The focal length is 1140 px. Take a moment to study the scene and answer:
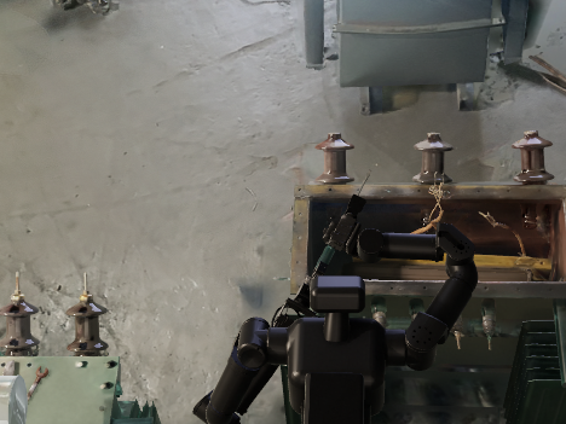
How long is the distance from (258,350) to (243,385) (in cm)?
14.7

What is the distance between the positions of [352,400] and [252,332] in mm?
388

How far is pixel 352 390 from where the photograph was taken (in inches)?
114.57

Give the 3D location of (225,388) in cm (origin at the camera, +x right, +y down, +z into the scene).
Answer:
(-16.0, 49.2, 319.7)

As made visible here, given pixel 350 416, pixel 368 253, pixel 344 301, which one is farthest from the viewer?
pixel 368 253

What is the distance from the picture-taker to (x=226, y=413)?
3.240m

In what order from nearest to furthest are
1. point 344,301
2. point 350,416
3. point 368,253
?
point 350,416 < point 344,301 < point 368,253

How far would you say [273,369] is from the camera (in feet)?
11.140

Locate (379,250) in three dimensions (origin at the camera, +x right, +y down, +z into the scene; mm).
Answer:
(274, 110, 3280)

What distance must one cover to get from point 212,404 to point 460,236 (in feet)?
2.776

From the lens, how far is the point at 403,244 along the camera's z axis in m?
3.286

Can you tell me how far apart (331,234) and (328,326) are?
355 mm

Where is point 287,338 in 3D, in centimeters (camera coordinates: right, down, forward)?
(1.1, 34.5, 311.9)

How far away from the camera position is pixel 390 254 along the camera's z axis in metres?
3.297

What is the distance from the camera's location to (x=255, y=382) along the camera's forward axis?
337.0cm

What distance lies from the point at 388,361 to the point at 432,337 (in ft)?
0.451

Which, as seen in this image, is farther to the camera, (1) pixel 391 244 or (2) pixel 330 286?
(1) pixel 391 244

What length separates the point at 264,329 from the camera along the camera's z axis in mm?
3180

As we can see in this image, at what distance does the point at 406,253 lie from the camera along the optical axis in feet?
10.791

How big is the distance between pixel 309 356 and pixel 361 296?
212 mm

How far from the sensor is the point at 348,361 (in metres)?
3.045

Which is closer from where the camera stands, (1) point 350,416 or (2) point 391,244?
(1) point 350,416

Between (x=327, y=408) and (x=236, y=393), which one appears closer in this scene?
(x=327, y=408)
